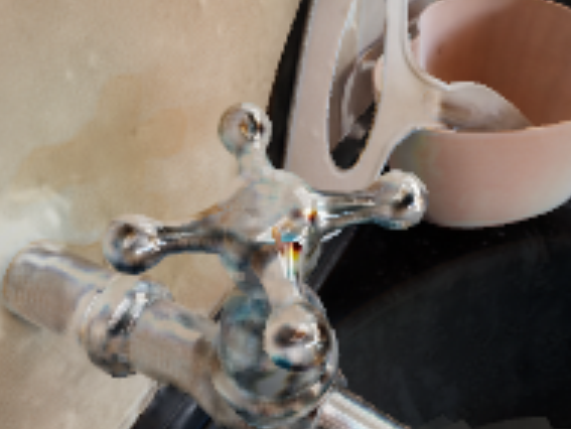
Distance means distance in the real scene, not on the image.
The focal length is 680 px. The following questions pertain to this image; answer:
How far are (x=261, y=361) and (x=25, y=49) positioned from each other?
9.2 centimetres

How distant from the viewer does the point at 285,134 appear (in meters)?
0.274

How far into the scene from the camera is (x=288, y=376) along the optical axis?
0.121 m

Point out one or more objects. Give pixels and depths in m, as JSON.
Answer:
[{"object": "silver tap handle", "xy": [276, 240], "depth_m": 0.096}]

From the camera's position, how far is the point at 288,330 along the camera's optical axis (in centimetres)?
8.7

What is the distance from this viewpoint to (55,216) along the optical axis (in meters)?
0.181

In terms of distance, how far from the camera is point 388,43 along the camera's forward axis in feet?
0.910

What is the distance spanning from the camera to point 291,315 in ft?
0.288

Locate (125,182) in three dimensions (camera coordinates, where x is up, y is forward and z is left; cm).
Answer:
(0.9, 20.3, 4.8)

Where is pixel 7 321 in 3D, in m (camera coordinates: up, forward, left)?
(-0.028, 0.176, 0.073)

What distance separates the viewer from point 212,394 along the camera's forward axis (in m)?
0.142

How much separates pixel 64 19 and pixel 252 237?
0.317 ft

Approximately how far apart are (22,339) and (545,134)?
0.714 feet

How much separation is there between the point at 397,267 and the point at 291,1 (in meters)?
0.138

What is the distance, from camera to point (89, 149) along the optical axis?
185mm
